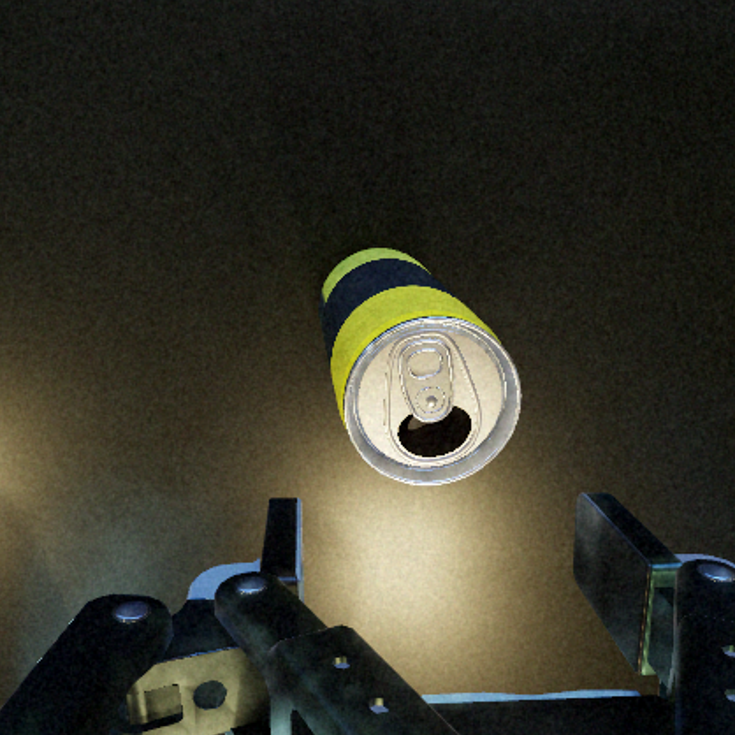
Q: distance between the point at <387, 482> and the drink can located at <414, 378> in centimetres? Just the number. 17.0
What is the depth value of the drink can located at <414, 378> in centimetres? Just the number. 22.3
How far back from the lens is the point at <32, 46> in centimetres? Just the number. 31.1
I'm trying to tell which is farther from the camera, the point at <415, 326> or the point at <524, 261>. point at <524, 261>
The point at <547, 412> is less than 55 centimetres from camera, true? True or false? True
Depth of the point at <387, 482> from the viewer in centimetres? Just the number. 38.3
